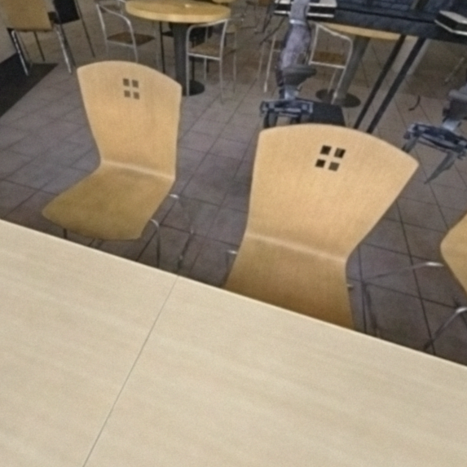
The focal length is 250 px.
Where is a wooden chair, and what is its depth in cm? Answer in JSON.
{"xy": [153, 131], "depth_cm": 102.7}
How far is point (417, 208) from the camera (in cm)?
178.9
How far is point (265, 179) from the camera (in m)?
0.78
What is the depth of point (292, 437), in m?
0.31
